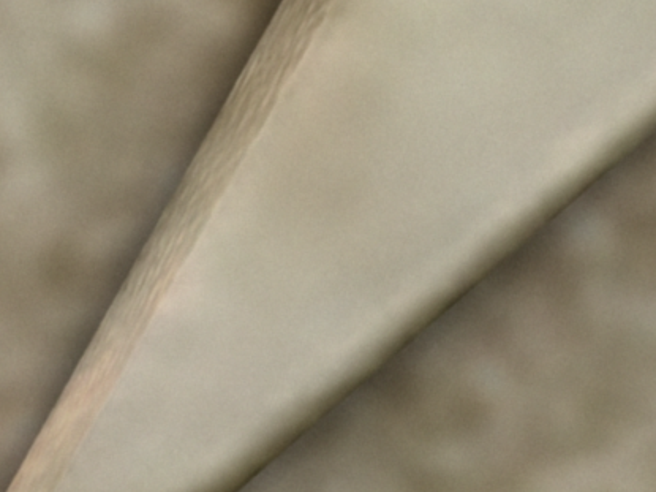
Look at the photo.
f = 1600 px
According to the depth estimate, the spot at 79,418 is 92 millimetres from the camera.
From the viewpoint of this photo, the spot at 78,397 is 95 millimetres away.
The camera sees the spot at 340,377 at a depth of 90 millimetres.
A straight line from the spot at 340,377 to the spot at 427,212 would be 10 millimetres long.
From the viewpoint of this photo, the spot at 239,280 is 88 millimetres away.
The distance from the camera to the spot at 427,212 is 88 millimetres.
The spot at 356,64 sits 86 millimetres from the camera.
